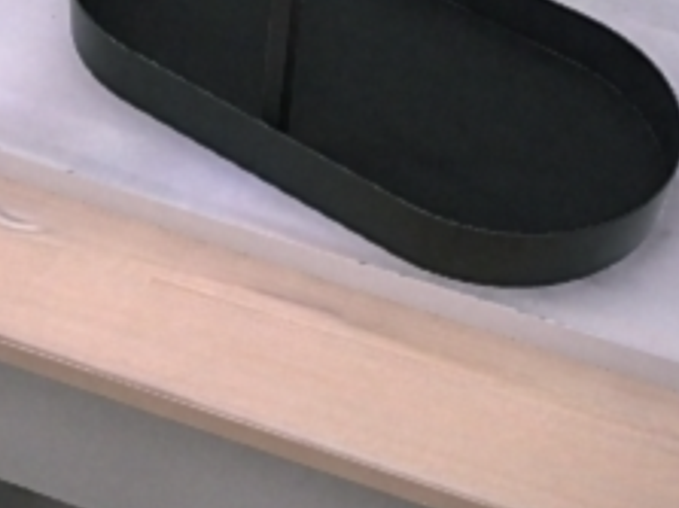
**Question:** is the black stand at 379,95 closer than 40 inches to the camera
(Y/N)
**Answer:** Y

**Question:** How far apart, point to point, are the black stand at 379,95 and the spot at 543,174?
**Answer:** approx. 3.3 inches

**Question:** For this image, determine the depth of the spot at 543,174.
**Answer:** approx. 25.8 inches

